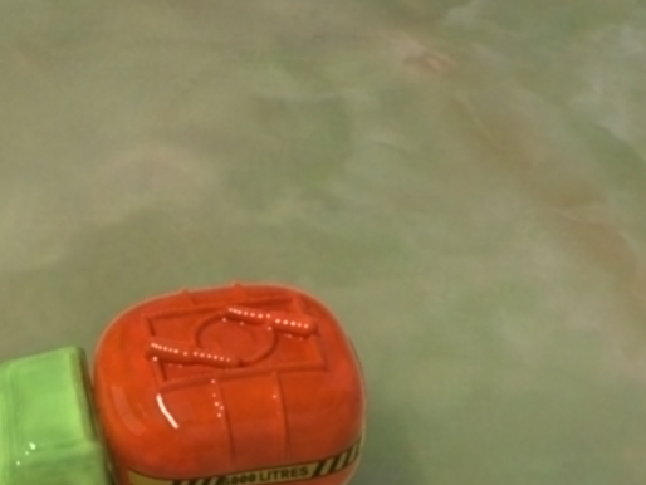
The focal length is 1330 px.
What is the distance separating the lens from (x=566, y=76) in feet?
0.888

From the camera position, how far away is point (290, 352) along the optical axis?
5.74 inches

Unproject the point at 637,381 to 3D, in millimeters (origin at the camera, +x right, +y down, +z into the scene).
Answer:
(46, 20, 201)

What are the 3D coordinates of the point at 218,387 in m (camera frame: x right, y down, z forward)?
(-0.011, 0.015, 0.140)

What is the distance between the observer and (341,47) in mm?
274

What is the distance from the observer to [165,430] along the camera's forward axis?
0.138m

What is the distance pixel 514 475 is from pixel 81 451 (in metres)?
0.068

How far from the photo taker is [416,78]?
0.266 m

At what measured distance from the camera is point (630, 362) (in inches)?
8.03

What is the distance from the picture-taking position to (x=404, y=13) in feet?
0.944

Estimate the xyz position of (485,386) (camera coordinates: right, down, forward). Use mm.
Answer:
(24, 21, 197)

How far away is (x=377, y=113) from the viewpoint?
0.255m

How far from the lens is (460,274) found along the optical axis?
0.714 ft
